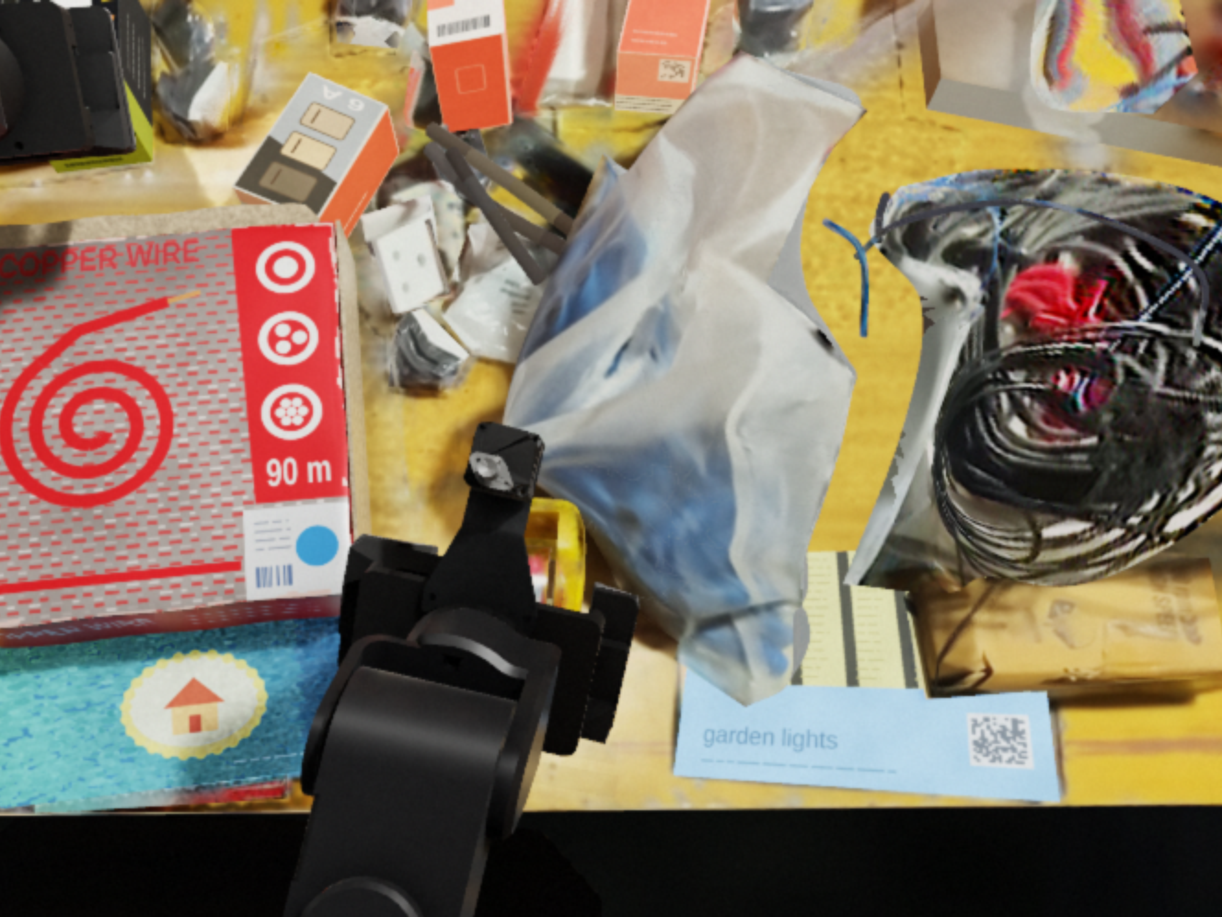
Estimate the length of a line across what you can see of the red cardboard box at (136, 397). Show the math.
True size ~ 23.9 cm
Edge pixels: (125, 215), (151, 633)
Size in the image = sqrt((151 - 125)**2 + (633 - 215)**2) = 419 px
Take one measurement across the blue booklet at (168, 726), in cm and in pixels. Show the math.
True size ~ 9.4 cm
Edge pixels: (161, 633), (174, 804)
Size in the image = sqrt((174 - 161)**2 + (804 - 633)**2) = 171 px
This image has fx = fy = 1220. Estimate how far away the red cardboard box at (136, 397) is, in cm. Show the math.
Depth = focal length * true size / size in the image = 1220 * 23.9 / 419 = 69.6 cm
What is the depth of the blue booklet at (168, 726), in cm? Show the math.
Depth = focal length * true size / size in the image = 1220 * 9.4 / 171 = 67.1 cm
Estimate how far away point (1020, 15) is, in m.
0.773
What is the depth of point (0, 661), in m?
0.674
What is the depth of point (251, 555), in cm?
64.1
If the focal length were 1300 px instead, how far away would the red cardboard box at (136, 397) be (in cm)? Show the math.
Depth = focal length * true size / size in the image = 1300 * 23.9 / 419 = 74.2 cm
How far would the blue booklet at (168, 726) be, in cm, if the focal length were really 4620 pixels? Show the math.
Depth = focal length * true size / size in the image = 4620 * 9.4 / 171 = 254.0 cm
